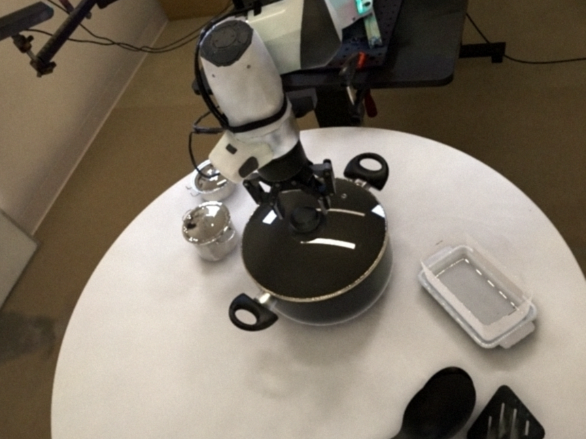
Operator: What's the grasp width for the clear plastic container at pixel (x=449, y=259)? Answer in a sentence.
Robot: It measures about 9.5 centimetres.
